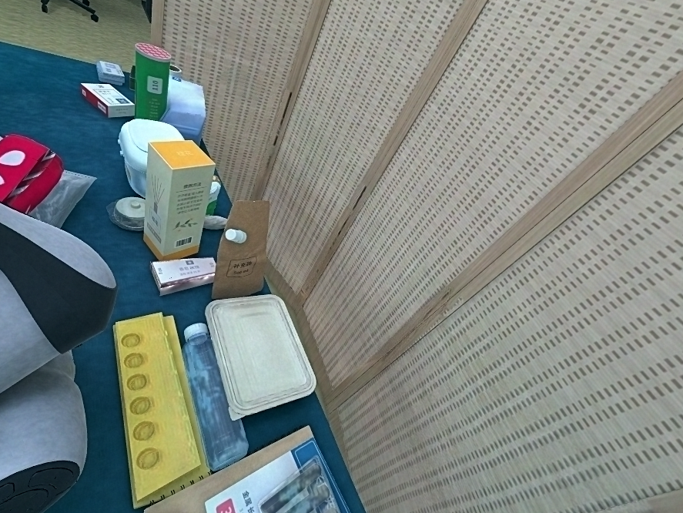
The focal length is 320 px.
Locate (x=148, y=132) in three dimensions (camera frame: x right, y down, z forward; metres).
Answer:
(-0.380, -0.244, 0.631)

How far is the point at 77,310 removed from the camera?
0.702ft

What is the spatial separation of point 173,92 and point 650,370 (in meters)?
1.147

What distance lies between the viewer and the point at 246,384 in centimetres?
43.9

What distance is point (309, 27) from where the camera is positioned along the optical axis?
1.083 m

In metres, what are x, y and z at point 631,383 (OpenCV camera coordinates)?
(0.436, 0.191, 0.473)

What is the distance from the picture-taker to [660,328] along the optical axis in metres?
0.452

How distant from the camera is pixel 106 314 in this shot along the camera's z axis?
0.796ft

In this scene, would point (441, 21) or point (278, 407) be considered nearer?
point (278, 407)

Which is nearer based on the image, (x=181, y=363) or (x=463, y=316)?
(x=181, y=363)

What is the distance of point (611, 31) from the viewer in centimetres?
53.2

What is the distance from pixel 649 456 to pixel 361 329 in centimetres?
76.1

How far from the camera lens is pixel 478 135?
74.1cm

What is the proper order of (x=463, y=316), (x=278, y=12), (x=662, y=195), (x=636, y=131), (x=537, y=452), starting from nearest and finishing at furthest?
(x=662, y=195) < (x=636, y=131) < (x=537, y=452) < (x=463, y=316) < (x=278, y=12)

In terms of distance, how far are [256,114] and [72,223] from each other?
86.9cm

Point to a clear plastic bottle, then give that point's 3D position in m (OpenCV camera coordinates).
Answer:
(214, 434), at (-0.156, 0.219, 0.393)

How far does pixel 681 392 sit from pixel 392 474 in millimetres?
719

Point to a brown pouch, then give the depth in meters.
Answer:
[233, 264], 0.527 meters

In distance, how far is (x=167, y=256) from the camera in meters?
0.576
